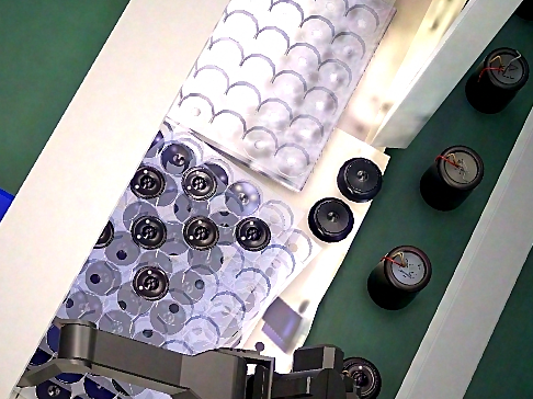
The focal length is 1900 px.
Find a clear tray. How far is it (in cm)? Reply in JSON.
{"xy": [95, 300], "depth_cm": 229.9}
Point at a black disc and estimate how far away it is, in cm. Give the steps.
Position in the image: (332, 227)
Opposite edges: (313, 206), (348, 234)
Size in pixels = sqrt((348 - 313)**2 + (234 - 206)**2) = 45 px
Actual size ~ 5.8 cm
Depth = focal length * actual size / size in pixels = 1900 * 5.8 / 45 = 244.9 cm
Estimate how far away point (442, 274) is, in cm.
247.8
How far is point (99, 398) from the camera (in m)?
2.294
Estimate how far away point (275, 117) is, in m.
2.463
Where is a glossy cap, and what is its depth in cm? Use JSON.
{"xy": [152, 185], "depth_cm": 235.9}
